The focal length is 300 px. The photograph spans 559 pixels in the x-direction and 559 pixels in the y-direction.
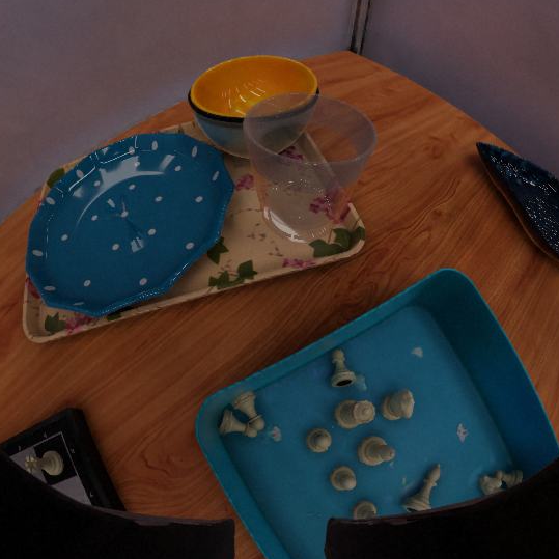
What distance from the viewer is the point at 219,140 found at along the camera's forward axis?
0.238 m

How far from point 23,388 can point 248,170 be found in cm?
28.6

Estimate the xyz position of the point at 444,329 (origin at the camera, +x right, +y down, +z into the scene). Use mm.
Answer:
(127, 36, 207)

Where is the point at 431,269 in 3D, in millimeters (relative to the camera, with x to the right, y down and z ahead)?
(131, -11, 239)

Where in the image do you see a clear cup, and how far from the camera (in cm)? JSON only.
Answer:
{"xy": [302, 184], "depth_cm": 16.9}

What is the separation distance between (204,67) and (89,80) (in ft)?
0.563

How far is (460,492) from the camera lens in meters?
0.152

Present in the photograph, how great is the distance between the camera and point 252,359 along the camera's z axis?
0.201 meters

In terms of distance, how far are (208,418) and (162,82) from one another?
0.421m

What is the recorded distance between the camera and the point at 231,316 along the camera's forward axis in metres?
0.215

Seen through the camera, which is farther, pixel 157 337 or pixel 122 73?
pixel 122 73

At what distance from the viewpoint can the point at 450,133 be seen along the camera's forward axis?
1.126 feet

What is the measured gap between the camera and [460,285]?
0.174 meters

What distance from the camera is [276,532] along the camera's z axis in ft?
0.471

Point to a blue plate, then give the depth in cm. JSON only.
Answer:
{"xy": [89, 227], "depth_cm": 23.7}

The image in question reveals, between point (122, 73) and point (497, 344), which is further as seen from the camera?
point (122, 73)

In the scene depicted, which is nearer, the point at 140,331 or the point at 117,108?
the point at 140,331

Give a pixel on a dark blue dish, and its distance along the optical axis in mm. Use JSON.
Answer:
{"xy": [552, 224], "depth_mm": 273}

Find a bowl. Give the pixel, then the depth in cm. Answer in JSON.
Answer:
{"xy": [214, 127], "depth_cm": 22.1}

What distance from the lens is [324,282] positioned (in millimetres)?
229

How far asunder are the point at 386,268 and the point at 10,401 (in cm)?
34.3
